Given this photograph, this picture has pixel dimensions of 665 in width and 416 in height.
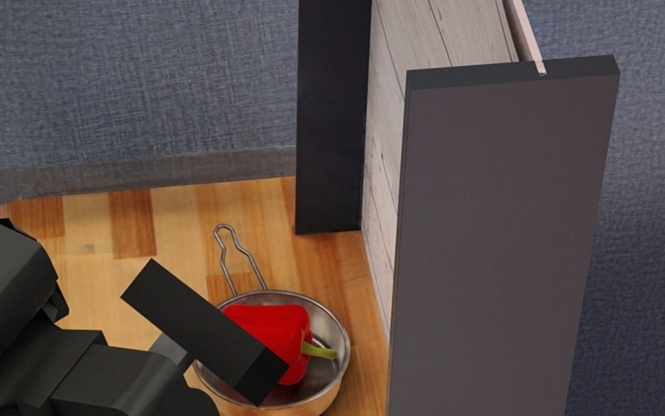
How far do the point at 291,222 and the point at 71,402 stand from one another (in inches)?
19.63

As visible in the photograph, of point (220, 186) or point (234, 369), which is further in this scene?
point (220, 186)

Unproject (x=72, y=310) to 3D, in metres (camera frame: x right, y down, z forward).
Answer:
(-0.168, 0.066, 1.202)

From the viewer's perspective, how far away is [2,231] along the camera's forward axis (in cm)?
79.9

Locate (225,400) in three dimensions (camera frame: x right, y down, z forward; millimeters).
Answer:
(-65, 116, 1121)

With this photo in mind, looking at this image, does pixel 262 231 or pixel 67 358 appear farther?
pixel 262 231

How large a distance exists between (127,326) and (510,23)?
484 mm

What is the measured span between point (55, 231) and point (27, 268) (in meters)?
0.46

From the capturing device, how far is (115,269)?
1.23m

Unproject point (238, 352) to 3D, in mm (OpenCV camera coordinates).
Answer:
(-44, 68, 870)

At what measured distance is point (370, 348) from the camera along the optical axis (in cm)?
118.4

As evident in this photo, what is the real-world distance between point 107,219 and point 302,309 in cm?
18.8

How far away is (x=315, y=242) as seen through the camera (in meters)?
1.25

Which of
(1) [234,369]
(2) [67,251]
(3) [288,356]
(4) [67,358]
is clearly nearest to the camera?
(4) [67,358]

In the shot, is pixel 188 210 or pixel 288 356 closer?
pixel 288 356

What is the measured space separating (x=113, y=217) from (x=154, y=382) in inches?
19.54

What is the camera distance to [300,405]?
3.651 feet

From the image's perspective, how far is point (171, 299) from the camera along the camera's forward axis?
2.959 feet

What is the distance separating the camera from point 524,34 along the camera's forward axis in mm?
761

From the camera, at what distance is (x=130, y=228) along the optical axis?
1258 millimetres

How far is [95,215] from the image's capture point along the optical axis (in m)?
1.27

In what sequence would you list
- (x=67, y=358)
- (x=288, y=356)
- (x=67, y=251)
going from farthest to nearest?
1. (x=67, y=251)
2. (x=288, y=356)
3. (x=67, y=358)

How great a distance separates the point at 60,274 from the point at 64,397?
0.45 m
